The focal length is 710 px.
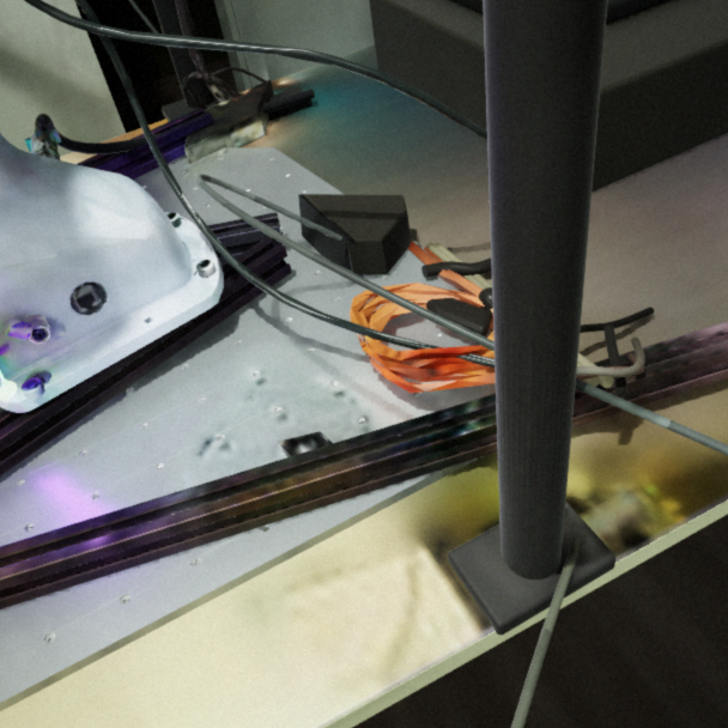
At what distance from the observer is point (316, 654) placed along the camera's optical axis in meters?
0.353

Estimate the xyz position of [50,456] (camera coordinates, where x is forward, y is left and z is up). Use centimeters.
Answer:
(46.2, 20.3, -6.0)

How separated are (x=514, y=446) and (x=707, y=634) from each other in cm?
104.4

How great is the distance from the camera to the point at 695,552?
1228 mm

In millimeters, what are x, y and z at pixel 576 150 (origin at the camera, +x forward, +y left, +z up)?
(192, -57, 57)

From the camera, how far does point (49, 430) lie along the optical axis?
462mm

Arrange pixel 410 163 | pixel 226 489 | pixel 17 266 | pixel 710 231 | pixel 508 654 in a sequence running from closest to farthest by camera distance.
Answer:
pixel 226 489 < pixel 17 266 < pixel 710 231 < pixel 410 163 < pixel 508 654

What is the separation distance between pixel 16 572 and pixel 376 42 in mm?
669

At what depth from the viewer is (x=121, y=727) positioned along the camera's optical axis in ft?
1.119

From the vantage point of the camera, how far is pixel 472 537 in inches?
15.26

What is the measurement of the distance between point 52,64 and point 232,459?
5.106ft

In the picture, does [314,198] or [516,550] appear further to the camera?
[314,198]

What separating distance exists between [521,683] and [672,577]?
318 millimetres

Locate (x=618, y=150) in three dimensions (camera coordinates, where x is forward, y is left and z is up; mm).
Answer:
(584, -208, 175)

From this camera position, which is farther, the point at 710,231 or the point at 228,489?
the point at 710,231

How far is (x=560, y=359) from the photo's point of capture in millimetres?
248

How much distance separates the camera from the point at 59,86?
167.8 cm

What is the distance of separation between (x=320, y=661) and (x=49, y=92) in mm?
1699

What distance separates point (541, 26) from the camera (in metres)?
0.168

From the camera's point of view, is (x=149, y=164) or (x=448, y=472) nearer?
(x=448, y=472)

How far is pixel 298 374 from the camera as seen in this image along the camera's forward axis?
0.484 meters

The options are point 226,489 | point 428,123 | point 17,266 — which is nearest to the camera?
point 226,489

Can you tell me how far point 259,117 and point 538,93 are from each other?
61.3 cm
